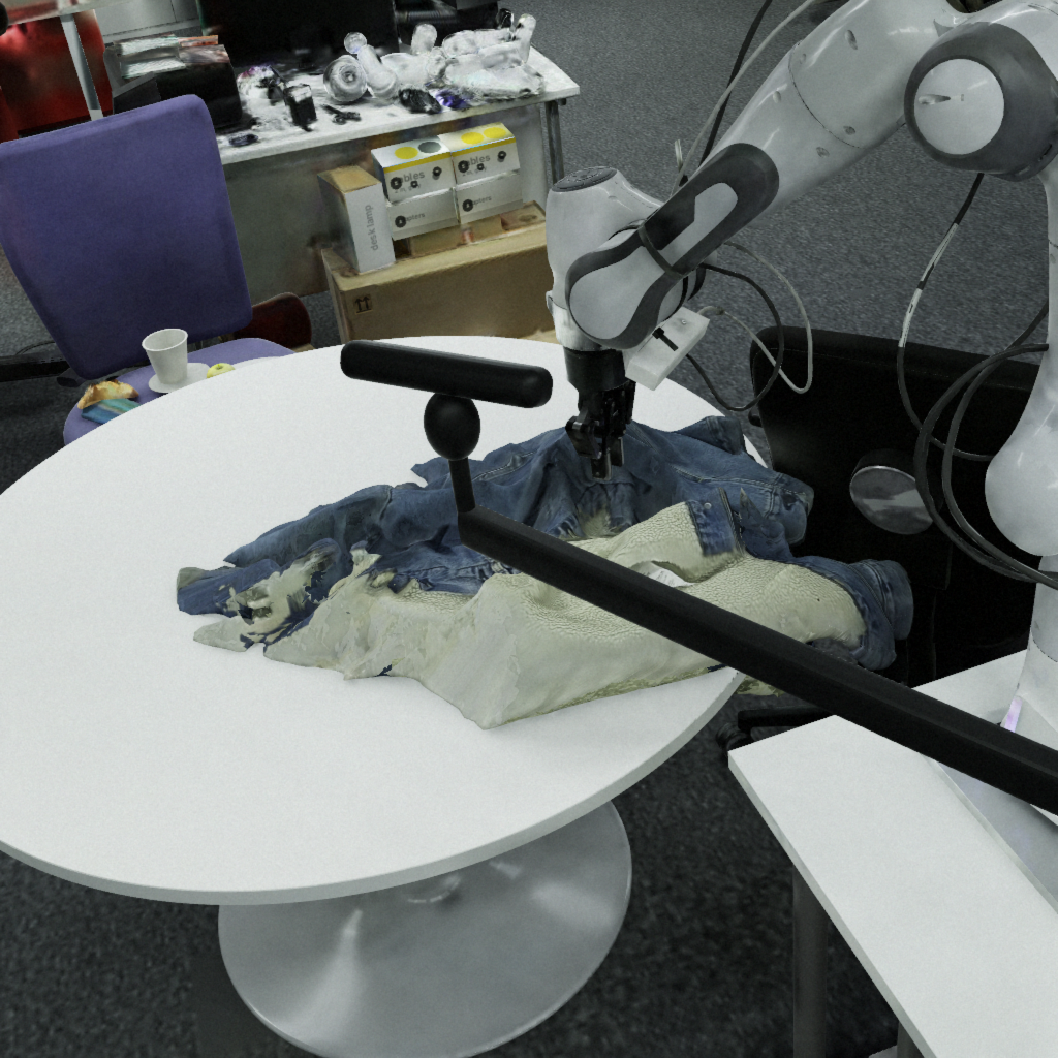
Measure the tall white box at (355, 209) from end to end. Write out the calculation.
True size ≈ 28.8 cm
Endpoints: (346, 164), (368, 270)
Apparent size = √((368 − 346)² + (270 − 164)²) = 108 px
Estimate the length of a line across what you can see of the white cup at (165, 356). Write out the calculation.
True size ≈ 11.1 cm
Endpoints: (165, 329), (165, 384)
Apparent size = 384 − 329 = 55 px
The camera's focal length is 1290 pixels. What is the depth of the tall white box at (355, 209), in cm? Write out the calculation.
Depth = focal length × true size / apparent size = 1290 × 28.8 / 108 = 344.0 cm
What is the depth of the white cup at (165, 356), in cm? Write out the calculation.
Depth = focal length × true size / apparent size = 1290 × 11.1 / 55 = 260.3 cm
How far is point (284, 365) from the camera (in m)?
2.246
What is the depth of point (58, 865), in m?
1.367
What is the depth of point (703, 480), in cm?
169.6
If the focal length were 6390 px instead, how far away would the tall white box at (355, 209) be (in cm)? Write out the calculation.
Depth = focal length × true size / apparent size = 6390 × 28.8 / 108 = 1704.0 cm
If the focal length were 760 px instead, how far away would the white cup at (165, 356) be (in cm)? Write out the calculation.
Depth = focal length × true size / apparent size = 760 × 11.1 / 55 = 153.4 cm
